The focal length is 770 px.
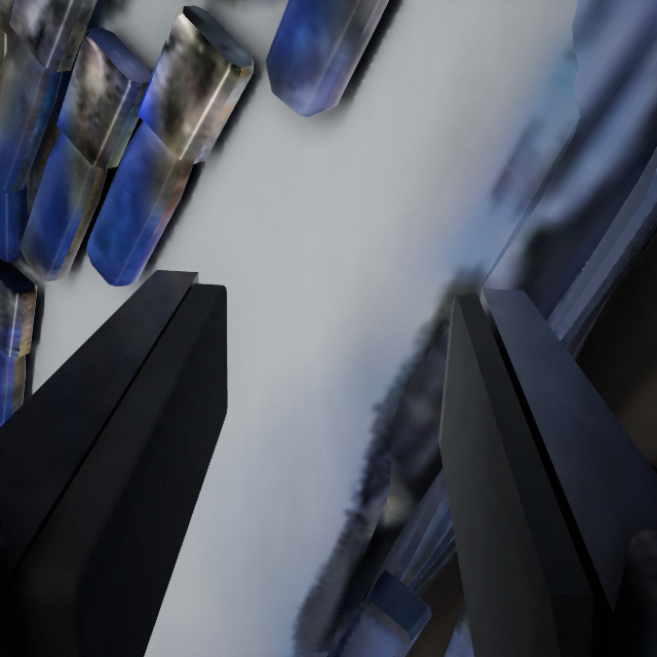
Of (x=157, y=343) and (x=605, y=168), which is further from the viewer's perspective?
(x=605, y=168)

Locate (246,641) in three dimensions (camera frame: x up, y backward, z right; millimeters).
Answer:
(-68, -168, -18)

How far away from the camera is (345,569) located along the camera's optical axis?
142 millimetres

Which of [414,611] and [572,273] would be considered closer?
[572,273]

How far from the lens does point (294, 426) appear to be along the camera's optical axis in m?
0.134

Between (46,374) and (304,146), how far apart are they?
9.6 centimetres

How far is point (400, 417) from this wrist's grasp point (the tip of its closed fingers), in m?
0.051

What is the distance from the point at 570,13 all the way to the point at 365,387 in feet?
0.203

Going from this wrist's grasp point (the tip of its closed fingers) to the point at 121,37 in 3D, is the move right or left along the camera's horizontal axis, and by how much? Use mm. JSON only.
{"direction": "left", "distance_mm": 34}

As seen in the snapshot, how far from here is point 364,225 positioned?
0.359 feet

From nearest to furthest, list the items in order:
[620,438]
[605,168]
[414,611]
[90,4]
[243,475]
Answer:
[620,438], [605,168], [90,4], [243,475], [414,611]

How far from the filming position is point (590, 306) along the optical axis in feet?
0.629

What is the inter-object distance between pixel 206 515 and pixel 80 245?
0.059 m

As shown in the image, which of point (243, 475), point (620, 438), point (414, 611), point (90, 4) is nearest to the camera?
point (620, 438)

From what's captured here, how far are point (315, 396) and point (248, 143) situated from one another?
0.042 m

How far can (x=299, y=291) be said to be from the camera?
12.1cm

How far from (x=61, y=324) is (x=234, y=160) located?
2.63 inches

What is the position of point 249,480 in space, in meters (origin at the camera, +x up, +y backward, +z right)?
(-0.029, -0.146, -0.015)

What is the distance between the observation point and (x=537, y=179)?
98mm

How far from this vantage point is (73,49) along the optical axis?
12.4cm

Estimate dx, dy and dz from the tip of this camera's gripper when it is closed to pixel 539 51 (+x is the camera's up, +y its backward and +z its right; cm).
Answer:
(3.4, -1.2, 2.4)

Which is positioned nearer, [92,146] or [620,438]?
[620,438]

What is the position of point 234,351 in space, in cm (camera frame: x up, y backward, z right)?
(-0.4, -13.5, -1.6)

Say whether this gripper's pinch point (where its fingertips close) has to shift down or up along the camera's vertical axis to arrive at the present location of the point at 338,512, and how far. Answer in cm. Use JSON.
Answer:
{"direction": "down", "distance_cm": 3.0}

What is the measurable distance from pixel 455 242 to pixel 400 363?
0.92 inches

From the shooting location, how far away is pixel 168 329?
0.063 meters

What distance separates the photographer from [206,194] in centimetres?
12.4
